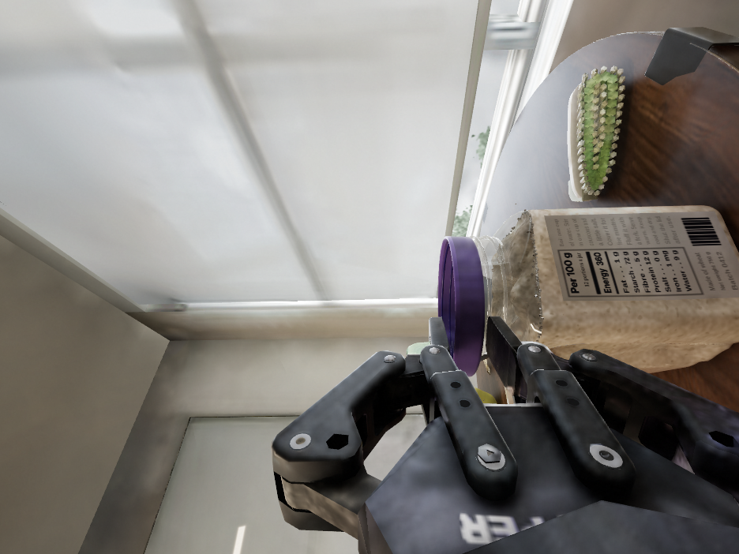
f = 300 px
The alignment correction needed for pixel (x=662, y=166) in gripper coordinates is 15.8 centimetres to the right and 9.2 centimetres up.
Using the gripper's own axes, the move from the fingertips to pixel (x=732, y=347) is 16.1 centimetres to the right, 1.3 centimetres down and 0.9 centimetres forward.
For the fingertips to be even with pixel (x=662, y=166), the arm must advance 9.6 centimetres.
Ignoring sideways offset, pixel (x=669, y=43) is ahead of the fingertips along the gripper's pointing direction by 11.7 centimetres.
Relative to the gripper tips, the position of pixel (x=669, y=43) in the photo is higher.
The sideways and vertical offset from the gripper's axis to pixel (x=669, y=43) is 15.6 centimetres to the right and 17.5 centimetres up.
